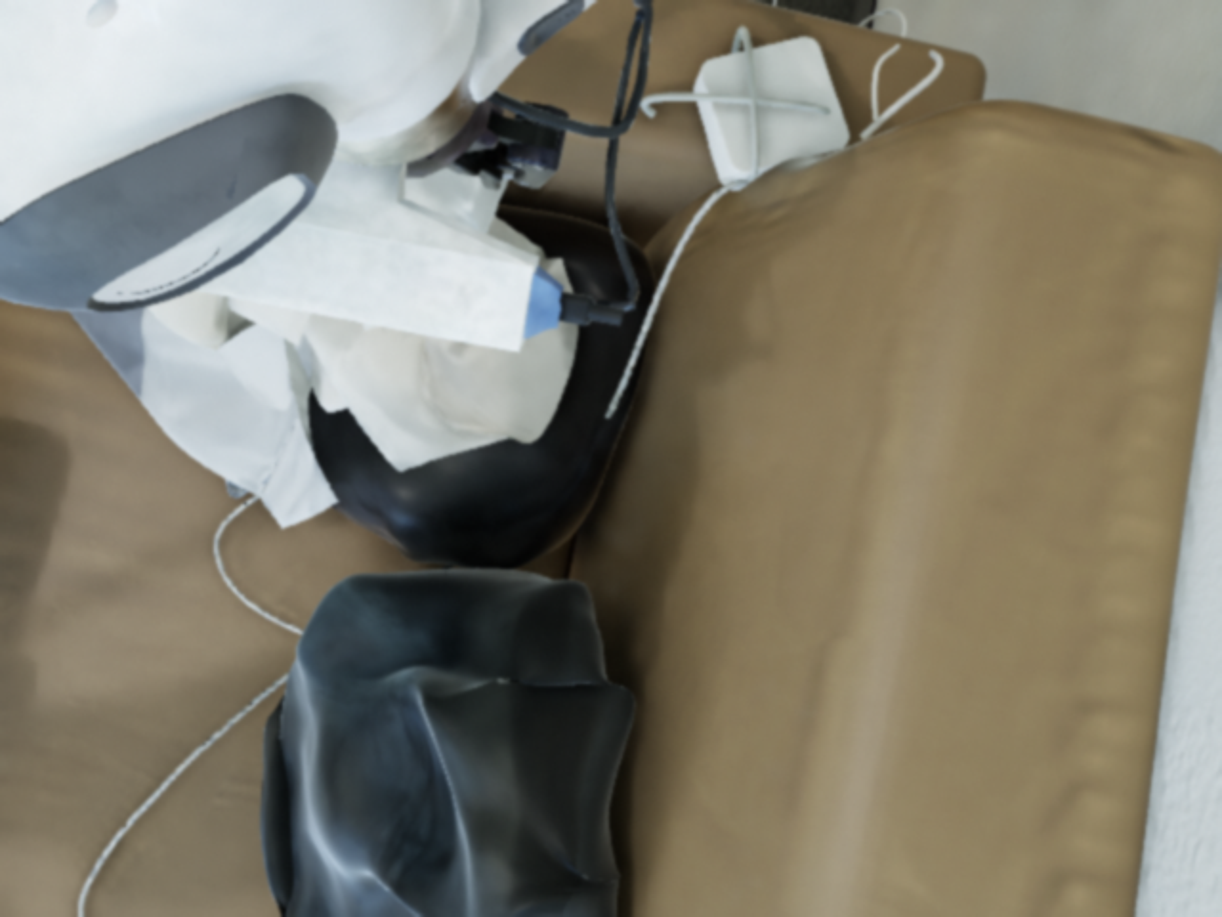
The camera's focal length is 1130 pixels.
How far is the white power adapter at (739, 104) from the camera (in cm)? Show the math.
Real size ≈ 7.1 cm
Opposite edges: (723, 55), (763, 172)
Size in pixels = √((763 - 723)² + (172 - 55)²) = 124 px
Distance = focal length · real size / size in pixels = 1130 · 7.1 / 124 = 64.7 cm
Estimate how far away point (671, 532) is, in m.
0.64
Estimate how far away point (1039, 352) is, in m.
0.50
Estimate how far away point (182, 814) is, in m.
0.84
